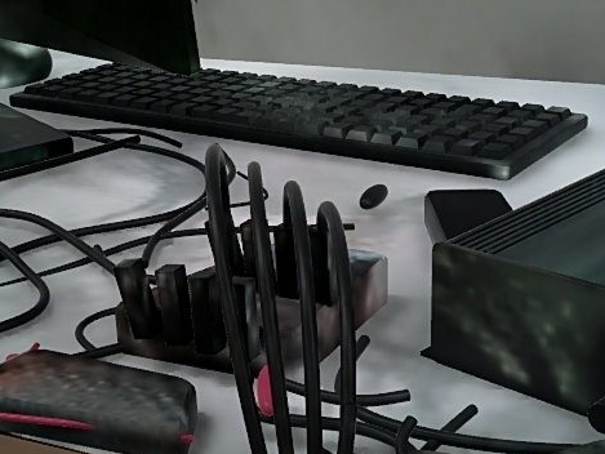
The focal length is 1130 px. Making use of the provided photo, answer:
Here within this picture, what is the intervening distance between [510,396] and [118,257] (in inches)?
9.98

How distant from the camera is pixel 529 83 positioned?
99.9 centimetres

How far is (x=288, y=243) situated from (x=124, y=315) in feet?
0.264

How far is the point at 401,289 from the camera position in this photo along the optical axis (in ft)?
1.892

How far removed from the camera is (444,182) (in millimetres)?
741

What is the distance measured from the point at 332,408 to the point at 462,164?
0.321 metres

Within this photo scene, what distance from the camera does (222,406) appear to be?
18.36 inches

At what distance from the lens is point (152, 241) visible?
63.4 cm

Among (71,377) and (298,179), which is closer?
(71,377)

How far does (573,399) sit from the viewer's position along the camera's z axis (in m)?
0.452

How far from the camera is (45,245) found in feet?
2.134

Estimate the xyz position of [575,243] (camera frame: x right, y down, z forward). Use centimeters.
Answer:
(11.3, 0.7, 47.3)

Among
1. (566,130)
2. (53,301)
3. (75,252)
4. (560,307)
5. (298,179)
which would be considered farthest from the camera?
(566,130)

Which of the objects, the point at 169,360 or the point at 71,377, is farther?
the point at 169,360

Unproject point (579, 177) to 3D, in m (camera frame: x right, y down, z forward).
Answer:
(0.180, -0.032, 0.743)

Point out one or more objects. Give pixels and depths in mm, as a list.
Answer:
- keyboard (446,143): 767 mm
- dark grey adapter (76,391): 449 mm

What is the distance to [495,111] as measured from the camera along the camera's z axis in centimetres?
83.9

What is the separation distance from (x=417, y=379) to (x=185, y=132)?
432 mm
